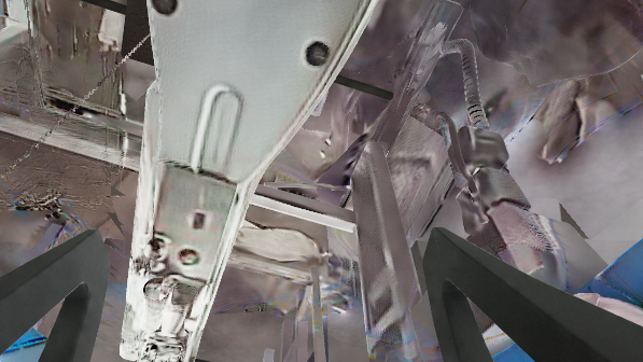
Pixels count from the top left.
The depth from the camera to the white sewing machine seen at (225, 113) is 0.158 m.
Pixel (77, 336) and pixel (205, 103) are 0.091 m apart.
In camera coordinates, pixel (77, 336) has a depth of 0.094 m.
